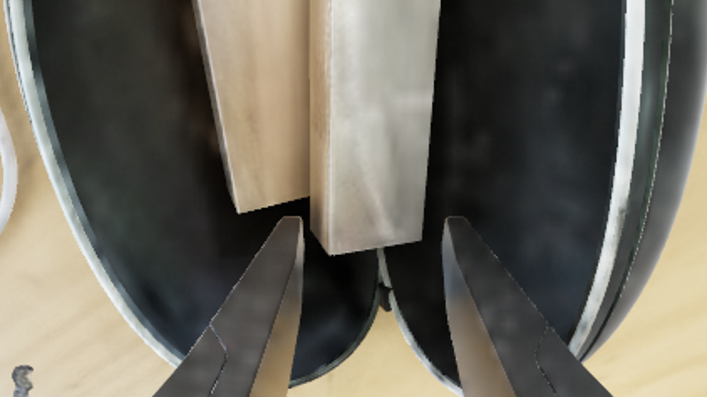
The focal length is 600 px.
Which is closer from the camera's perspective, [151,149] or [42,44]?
[42,44]

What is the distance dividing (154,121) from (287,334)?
62mm

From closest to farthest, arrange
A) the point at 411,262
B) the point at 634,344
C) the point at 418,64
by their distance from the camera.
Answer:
the point at 418,64
the point at 411,262
the point at 634,344

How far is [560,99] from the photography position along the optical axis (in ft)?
0.43

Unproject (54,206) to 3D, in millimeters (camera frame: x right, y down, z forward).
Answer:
(-91, 3, 183)

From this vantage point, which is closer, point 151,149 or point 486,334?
point 486,334

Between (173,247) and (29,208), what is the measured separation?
6.2 cm

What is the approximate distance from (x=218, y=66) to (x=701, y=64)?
92 millimetres

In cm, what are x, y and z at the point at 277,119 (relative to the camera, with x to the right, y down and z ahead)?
(-1.8, -1.9, 14.1)

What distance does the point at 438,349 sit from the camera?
0.543 ft

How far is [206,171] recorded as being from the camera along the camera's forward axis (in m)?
0.15

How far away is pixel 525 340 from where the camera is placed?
9.9cm

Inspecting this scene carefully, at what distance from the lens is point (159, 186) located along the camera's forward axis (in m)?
0.15

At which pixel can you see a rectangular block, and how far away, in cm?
[377,188], 13.8 cm

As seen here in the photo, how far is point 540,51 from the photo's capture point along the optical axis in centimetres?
13.2

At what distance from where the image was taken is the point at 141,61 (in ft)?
0.44

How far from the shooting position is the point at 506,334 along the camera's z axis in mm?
100

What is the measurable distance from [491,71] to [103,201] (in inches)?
3.73
